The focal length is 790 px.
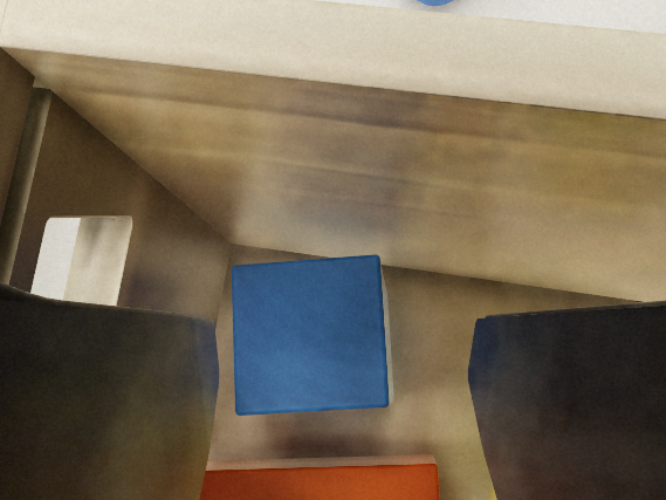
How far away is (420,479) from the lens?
0.176m

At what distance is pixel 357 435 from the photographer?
0.680ft

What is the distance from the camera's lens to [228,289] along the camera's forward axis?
217 millimetres

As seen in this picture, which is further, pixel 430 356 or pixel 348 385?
pixel 430 356

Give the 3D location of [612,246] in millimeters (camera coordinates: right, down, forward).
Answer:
(52, -1, 149)

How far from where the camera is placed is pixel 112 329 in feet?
0.201

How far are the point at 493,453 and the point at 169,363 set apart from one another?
0.148ft

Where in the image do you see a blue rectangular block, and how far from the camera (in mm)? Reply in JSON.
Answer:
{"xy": [297, 326], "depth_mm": 152}

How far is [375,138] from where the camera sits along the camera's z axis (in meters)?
0.107

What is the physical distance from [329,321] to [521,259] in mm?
50

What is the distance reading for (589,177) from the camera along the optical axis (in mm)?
109

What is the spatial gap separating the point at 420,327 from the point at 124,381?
0.497 ft

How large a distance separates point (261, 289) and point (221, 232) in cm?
5.2

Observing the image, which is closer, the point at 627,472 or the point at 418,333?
the point at 627,472

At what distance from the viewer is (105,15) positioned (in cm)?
9.3

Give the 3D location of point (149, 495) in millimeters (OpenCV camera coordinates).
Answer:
(-17, 23, 74)

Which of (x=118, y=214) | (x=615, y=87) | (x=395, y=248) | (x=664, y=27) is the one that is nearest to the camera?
(x=615, y=87)

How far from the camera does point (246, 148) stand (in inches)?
4.76
